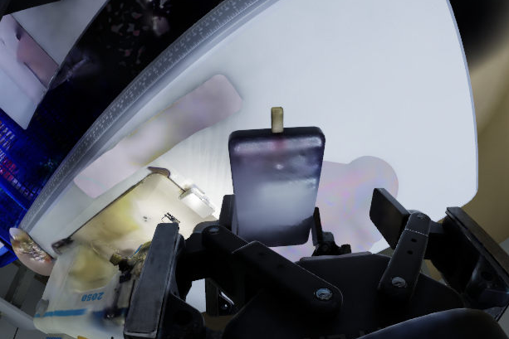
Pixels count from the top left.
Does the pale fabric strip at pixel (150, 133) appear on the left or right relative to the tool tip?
Left.

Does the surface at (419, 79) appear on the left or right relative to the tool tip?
Right.

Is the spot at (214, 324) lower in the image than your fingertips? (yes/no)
Yes.

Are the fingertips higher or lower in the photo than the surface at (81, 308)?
Higher.

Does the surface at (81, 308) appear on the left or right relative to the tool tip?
Left.

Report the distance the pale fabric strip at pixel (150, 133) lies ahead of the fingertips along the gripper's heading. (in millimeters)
201 mm.

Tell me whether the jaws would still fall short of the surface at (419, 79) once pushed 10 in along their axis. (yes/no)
No.

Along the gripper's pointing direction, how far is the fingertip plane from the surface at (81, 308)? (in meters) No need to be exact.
0.09 m.

